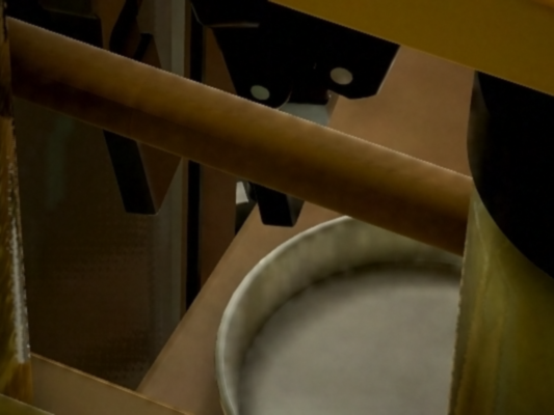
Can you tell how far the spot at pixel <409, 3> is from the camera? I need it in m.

0.237m.

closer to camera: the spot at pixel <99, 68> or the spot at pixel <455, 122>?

The spot at pixel <99, 68>.

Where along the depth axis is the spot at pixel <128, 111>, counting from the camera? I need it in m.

0.346m.

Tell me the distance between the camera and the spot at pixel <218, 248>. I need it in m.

1.366m.

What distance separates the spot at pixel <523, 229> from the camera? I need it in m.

0.259m.

